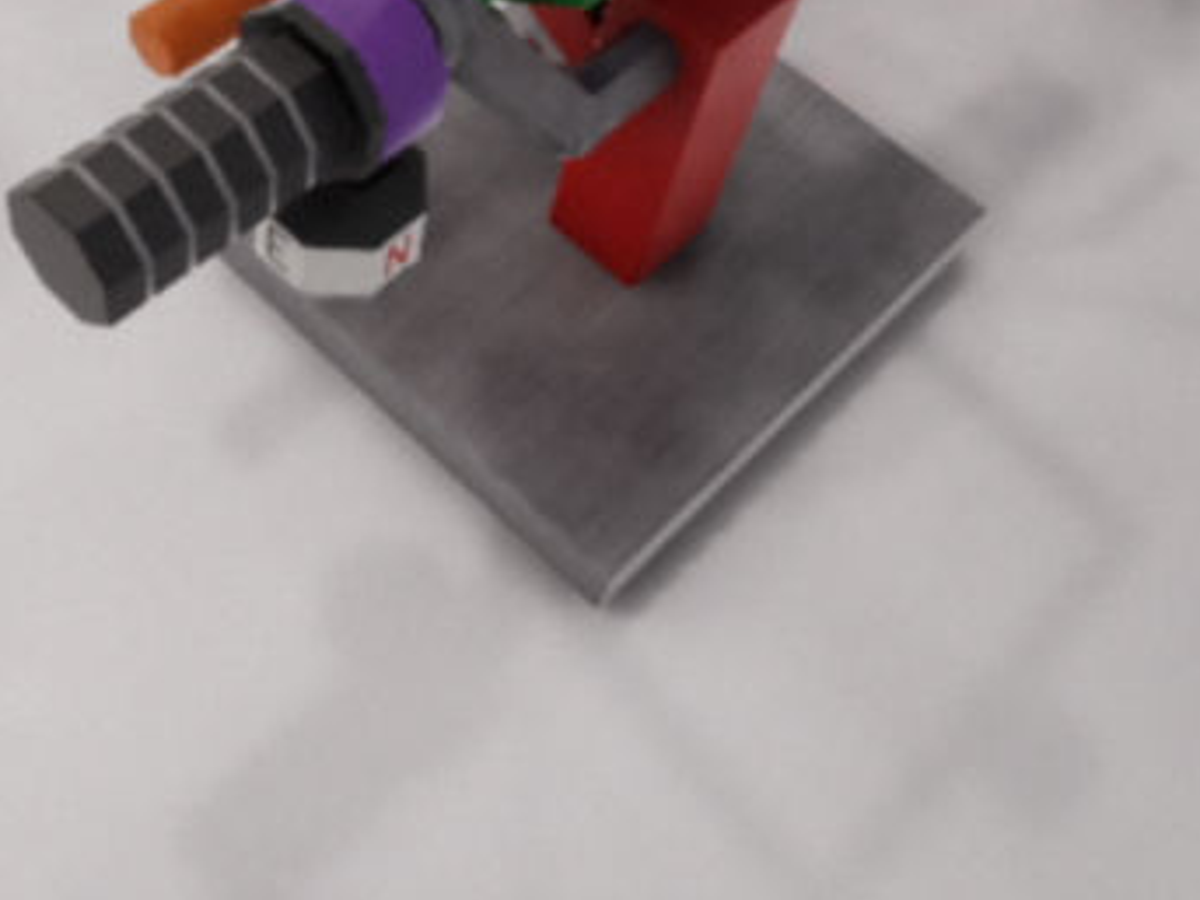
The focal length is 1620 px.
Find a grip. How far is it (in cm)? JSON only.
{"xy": [292, 134], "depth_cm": 24.4}
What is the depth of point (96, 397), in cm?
38.3
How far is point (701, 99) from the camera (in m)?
0.334
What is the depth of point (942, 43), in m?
0.474
